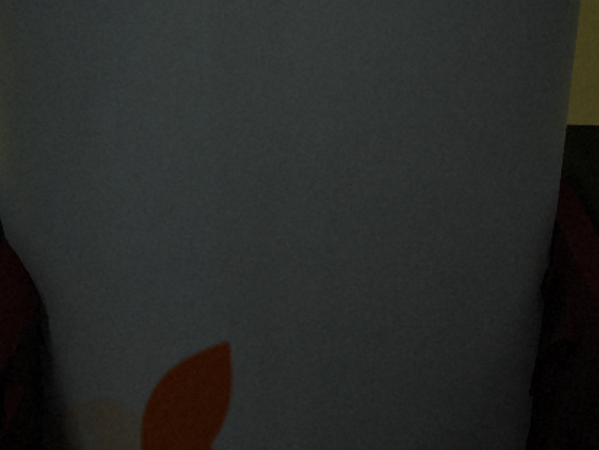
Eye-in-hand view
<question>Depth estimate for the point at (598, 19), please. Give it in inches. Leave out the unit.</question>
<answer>14.1</answer>
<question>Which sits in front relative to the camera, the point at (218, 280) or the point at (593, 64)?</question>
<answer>point at (218, 280)</answer>
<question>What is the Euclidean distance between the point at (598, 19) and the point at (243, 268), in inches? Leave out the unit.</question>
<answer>13.2</answer>
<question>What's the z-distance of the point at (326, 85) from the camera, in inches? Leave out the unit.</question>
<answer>1.8</answer>
